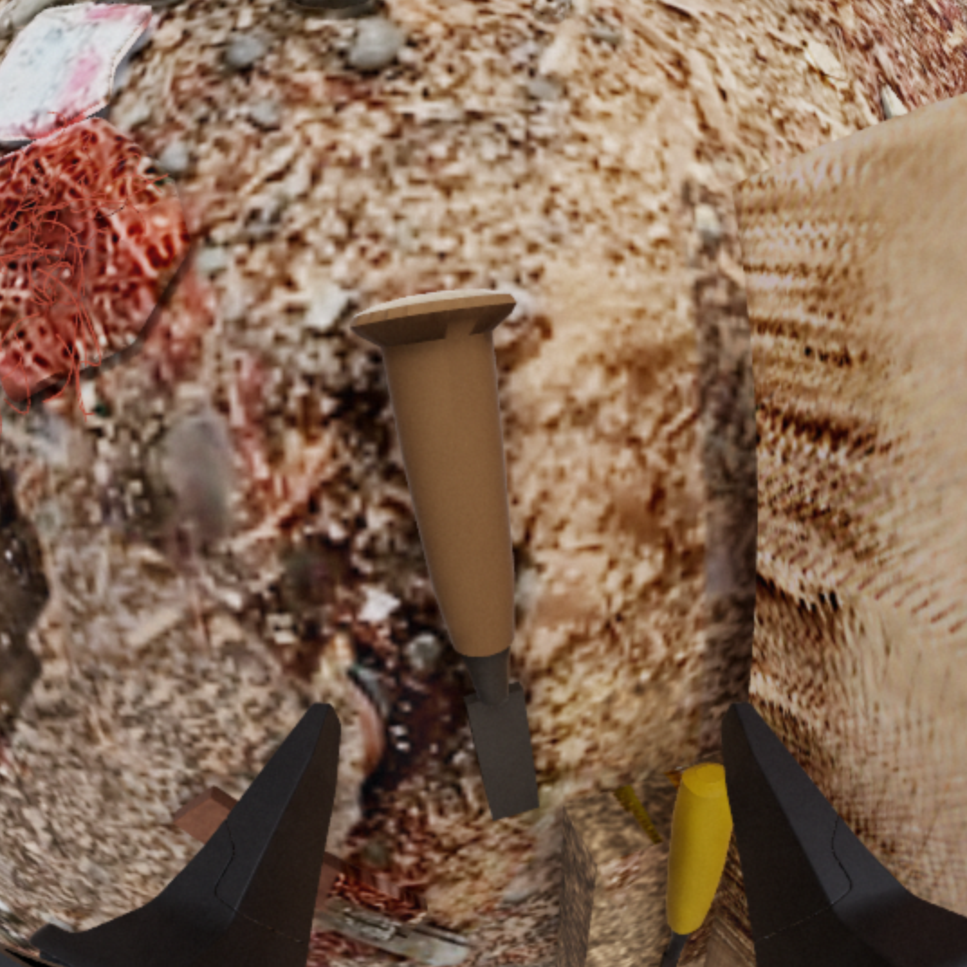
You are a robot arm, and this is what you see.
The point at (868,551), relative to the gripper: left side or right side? right
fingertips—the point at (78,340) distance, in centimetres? 19.3 centimetres in a straight line.
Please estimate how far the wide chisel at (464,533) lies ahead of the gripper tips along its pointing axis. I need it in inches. Around 2.8 inches to go.
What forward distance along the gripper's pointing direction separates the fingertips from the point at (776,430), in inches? 3.6 inches forward.
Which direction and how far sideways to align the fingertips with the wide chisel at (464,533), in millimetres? From here, 20 millimetres left.
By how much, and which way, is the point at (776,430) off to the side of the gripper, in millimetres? It's 85 millimetres right.
